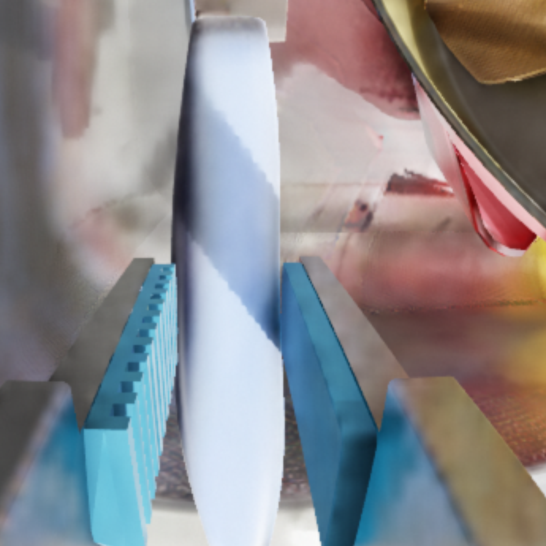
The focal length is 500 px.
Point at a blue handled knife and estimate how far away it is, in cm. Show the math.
Pixel: (225, 91)
Opposite edges: (172, 215), (279, 217)
Size in pixels = √((279 - 172)² + (217 - 215)²) = 107 px
True size ≈ 1.8 cm
Distance from the camera = focal length · true size / size in pixels = 500 · 1.8 / 107 = 8.4 cm
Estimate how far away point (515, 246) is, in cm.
12.0
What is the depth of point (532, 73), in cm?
11.7
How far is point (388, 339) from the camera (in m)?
0.19
